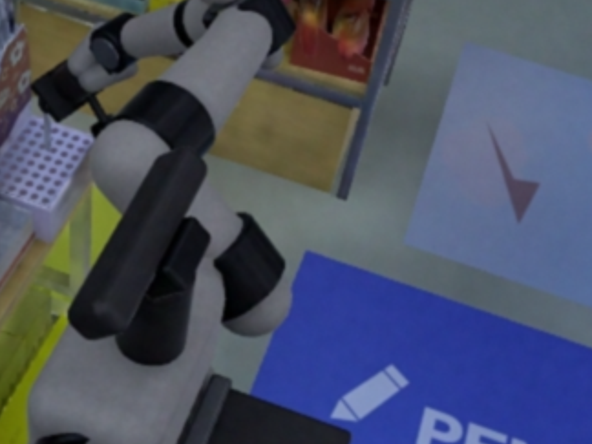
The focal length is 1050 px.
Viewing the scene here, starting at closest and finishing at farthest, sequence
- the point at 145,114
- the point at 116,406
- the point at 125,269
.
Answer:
the point at 125,269, the point at 116,406, the point at 145,114

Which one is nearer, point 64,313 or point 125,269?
point 125,269

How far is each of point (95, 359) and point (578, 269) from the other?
216.4 centimetres

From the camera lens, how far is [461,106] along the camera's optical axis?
316.7 cm

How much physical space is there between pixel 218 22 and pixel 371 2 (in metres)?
1.525

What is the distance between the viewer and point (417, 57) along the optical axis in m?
3.288

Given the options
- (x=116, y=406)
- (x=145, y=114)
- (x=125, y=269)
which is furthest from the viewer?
(x=145, y=114)

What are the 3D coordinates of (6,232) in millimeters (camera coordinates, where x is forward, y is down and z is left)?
(1616, 17, 447)

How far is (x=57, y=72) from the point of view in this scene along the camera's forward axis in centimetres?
146.2

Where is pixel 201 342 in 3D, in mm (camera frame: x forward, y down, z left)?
(902, 103, 80)

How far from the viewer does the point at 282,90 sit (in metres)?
2.627

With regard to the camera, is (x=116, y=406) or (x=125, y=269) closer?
(x=125, y=269)

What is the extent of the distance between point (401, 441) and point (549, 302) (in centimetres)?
60.3

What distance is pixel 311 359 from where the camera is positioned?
2499 mm

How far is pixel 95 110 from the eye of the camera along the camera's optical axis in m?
1.476

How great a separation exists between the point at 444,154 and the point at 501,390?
0.772m

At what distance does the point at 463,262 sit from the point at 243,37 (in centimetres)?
180.0

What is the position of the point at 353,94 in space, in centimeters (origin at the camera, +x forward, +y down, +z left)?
(257.4, -31.5, -14.2)

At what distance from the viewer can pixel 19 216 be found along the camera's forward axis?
1604 millimetres

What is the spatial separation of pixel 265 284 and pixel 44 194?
710 mm

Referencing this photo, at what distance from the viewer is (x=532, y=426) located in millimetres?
2478

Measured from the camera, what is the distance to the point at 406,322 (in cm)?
261.3
